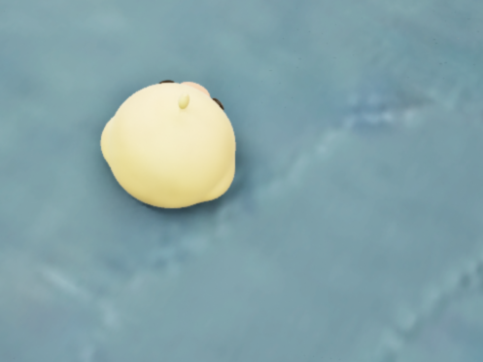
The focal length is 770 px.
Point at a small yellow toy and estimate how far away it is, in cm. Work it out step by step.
Position in the image: (150, 154)
Endpoints: (113, 173), (229, 121)
Apparent size = sqrt((229 - 113)^2 + (173 - 121)^2) = 127 px
Real size ≈ 3.3 cm
Distance from the camera = focal length * real size / apparent size = 770 * 3.3 / 127 = 20.0 cm
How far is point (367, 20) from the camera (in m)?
0.249
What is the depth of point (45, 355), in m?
0.191
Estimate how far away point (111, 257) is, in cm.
20.3
